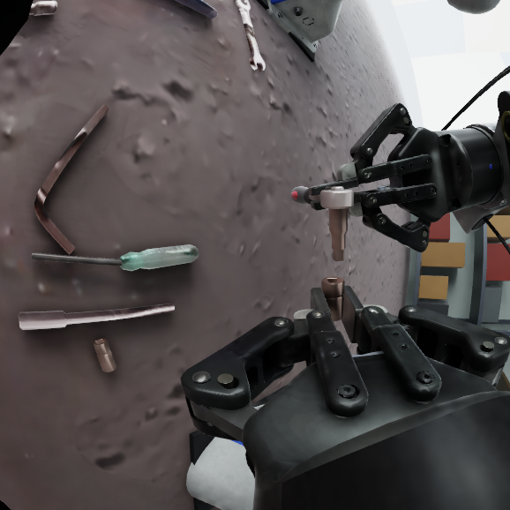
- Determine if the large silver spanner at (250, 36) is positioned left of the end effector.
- yep
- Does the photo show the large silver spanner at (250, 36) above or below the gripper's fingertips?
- above
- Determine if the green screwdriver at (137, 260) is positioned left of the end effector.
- yep
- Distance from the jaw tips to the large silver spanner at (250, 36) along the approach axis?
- 17.5 cm
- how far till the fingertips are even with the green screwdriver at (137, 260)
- 1.5 cm
